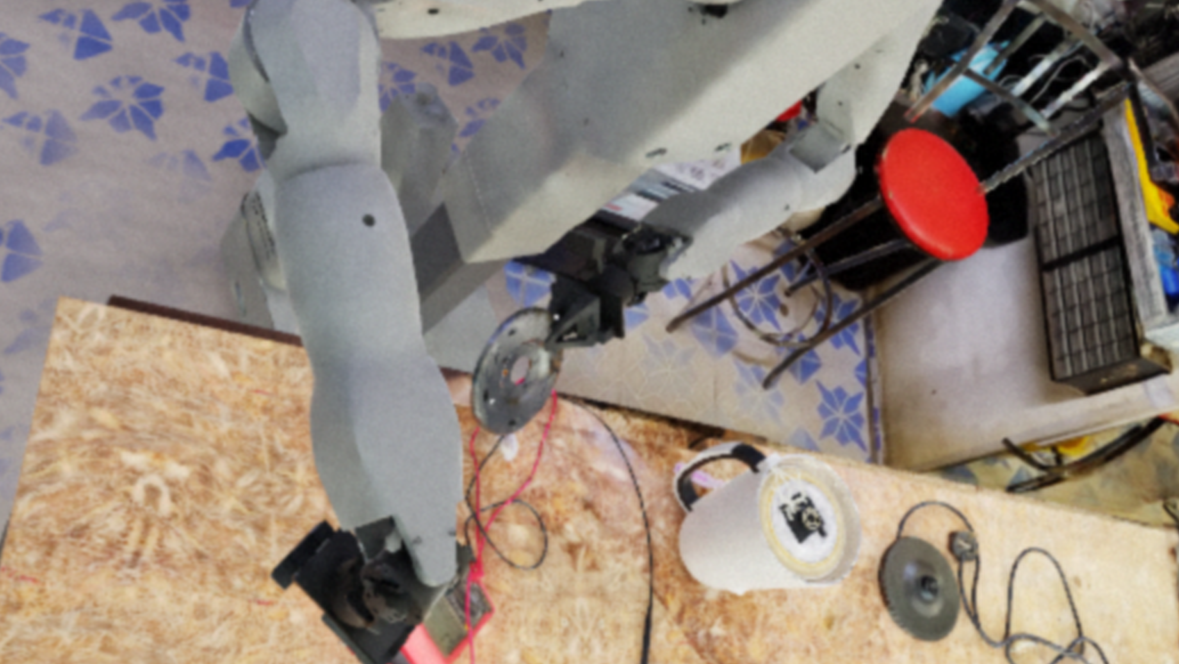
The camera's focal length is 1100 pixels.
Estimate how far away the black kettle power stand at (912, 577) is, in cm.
158.4
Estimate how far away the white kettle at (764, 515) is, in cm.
141.9
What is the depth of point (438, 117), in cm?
200.4
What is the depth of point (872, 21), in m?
1.213
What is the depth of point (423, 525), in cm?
81.1
